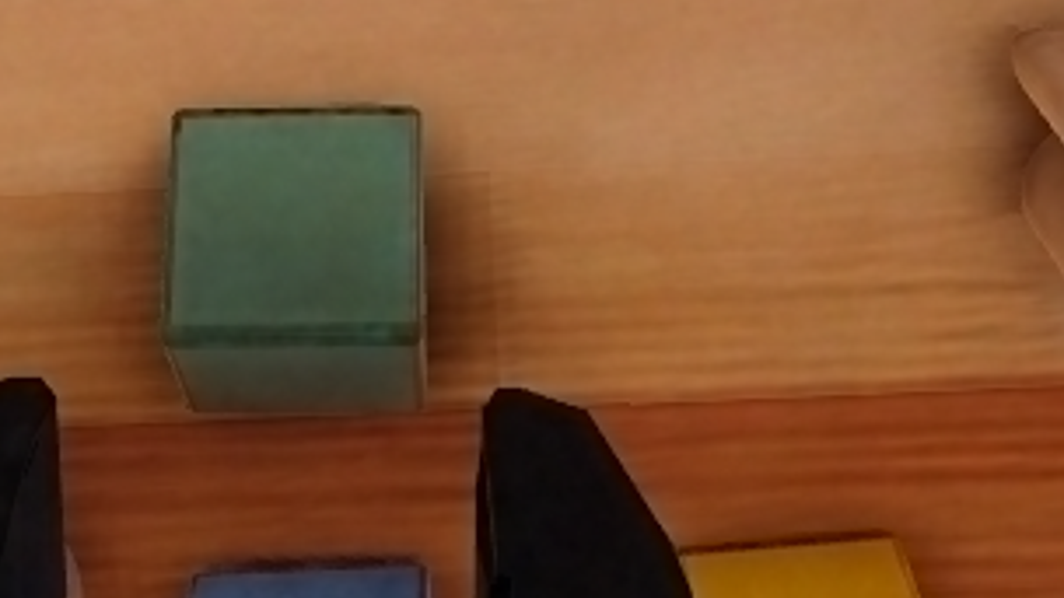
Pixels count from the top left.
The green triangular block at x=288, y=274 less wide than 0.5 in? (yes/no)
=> no
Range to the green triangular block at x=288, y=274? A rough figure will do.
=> 23 cm
